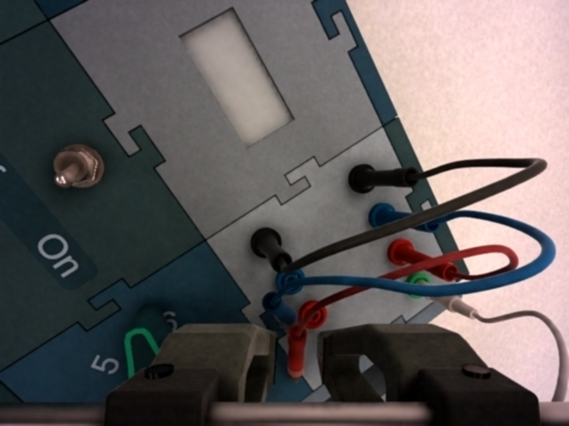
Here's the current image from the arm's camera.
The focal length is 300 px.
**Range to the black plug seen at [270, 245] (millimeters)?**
121 millimeters

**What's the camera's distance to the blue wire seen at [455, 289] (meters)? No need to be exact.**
0.06 meters

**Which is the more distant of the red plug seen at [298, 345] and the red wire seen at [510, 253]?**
the red plug

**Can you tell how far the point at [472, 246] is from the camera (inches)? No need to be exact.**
11 inches

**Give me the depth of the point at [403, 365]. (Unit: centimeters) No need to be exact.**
6 centimeters

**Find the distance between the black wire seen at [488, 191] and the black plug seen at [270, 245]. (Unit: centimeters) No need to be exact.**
8 centimeters

